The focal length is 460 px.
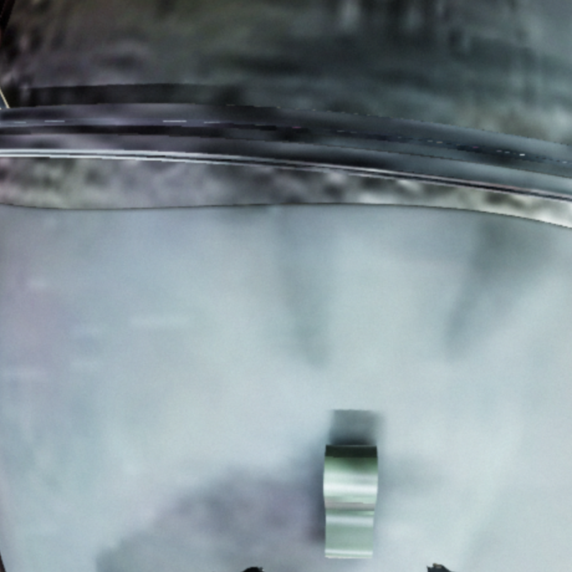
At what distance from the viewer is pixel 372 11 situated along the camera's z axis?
16.9cm

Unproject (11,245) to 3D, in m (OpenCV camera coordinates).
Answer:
(-0.139, -0.018, 0.203)

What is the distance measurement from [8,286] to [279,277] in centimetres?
14.1

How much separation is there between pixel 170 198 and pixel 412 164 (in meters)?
0.100

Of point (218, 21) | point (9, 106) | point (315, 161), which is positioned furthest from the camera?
point (9, 106)

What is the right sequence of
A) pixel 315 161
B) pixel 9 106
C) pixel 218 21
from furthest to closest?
pixel 9 106, pixel 218 21, pixel 315 161

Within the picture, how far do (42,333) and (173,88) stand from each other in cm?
12.9

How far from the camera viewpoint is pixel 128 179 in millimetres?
191

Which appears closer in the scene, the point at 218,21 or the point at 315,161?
the point at 315,161

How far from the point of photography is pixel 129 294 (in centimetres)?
19.4

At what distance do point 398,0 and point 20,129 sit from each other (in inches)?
7.16

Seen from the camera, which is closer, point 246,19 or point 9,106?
point 246,19

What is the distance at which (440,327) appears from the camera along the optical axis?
0.174 meters

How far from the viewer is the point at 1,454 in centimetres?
21.6

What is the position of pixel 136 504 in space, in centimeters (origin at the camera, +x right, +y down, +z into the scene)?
(-7.7, 10.7, 20.3)

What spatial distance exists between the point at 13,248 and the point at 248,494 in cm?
16.2

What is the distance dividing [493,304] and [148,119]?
0.155 metres

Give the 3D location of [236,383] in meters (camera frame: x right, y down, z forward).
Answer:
(-0.021, 0.041, 0.189)

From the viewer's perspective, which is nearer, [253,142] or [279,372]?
[253,142]

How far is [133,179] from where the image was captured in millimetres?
191

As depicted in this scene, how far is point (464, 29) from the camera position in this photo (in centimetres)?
16.4

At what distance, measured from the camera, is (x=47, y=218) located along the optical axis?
198mm

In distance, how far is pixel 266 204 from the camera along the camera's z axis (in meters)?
0.181
